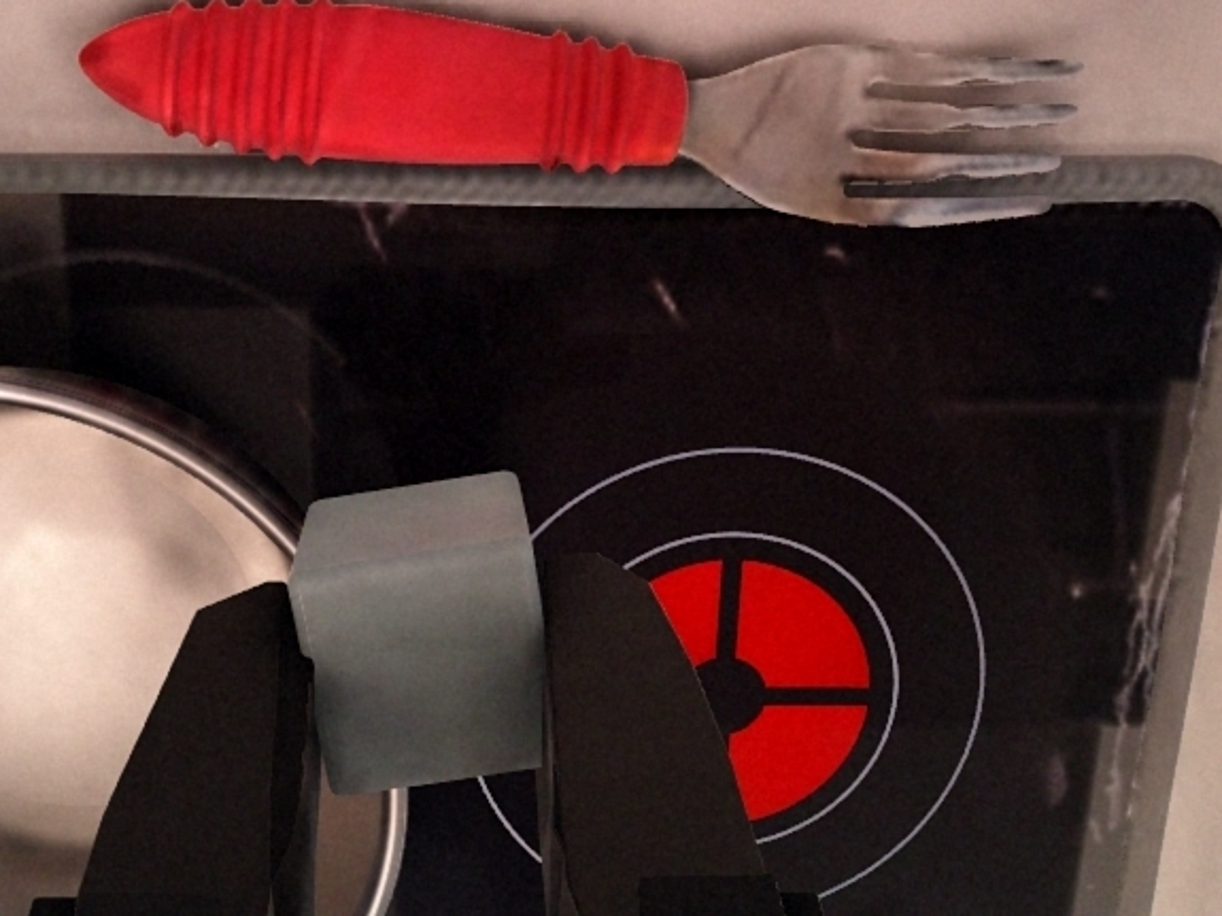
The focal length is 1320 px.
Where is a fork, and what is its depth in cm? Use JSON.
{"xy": [230, 60], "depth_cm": 19.4}
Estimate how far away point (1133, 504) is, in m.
0.221
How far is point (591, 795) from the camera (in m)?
0.112
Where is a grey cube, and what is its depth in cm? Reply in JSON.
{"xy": [460, 638], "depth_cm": 12.8}
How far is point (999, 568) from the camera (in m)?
0.224
